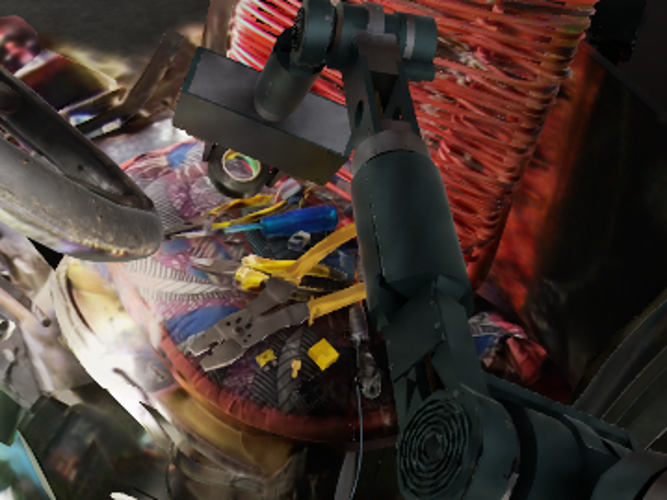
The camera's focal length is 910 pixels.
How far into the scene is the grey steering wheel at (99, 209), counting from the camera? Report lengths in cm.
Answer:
57.7 centimetres
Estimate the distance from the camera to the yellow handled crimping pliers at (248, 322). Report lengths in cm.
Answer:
88.7 centimetres
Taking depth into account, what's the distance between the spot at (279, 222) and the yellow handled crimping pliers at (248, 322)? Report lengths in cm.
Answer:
15.5 centimetres
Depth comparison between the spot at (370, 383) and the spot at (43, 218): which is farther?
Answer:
The spot at (370, 383)
